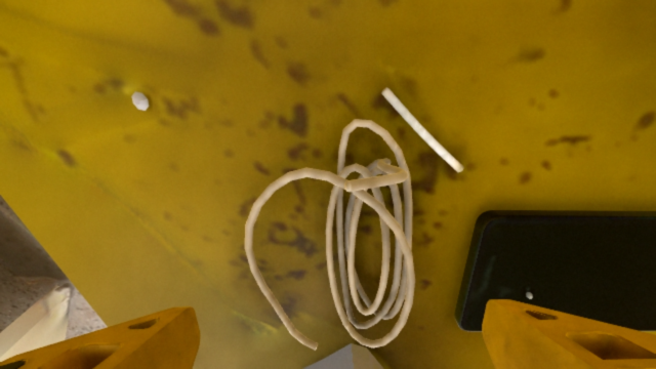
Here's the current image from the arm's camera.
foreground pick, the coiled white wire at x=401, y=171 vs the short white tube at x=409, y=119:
the coiled white wire
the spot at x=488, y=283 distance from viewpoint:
5.8in
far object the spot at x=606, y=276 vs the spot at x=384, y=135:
the spot at x=606, y=276
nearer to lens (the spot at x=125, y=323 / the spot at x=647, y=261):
the spot at x=125, y=323
